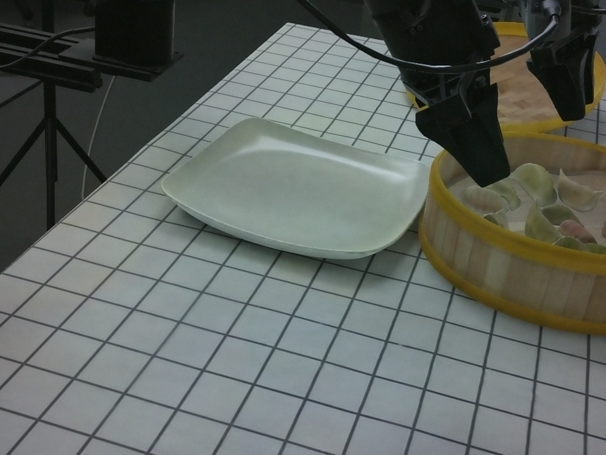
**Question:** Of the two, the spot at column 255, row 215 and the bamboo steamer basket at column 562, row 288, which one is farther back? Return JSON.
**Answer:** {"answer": "spot at column 255, row 215"}

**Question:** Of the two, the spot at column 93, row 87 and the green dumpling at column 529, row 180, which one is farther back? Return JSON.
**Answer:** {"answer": "spot at column 93, row 87"}

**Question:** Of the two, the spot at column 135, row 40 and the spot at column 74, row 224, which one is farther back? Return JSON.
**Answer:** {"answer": "spot at column 135, row 40"}

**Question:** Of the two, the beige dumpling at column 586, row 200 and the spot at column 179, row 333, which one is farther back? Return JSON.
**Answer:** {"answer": "beige dumpling at column 586, row 200"}

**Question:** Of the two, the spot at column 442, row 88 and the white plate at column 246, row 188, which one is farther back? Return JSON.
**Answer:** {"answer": "white plate at column 246, row 188"}

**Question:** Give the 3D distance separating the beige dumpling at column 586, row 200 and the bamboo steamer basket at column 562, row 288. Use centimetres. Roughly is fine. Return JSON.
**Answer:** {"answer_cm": 17}

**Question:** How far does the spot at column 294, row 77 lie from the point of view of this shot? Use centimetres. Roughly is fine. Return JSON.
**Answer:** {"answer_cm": 123}

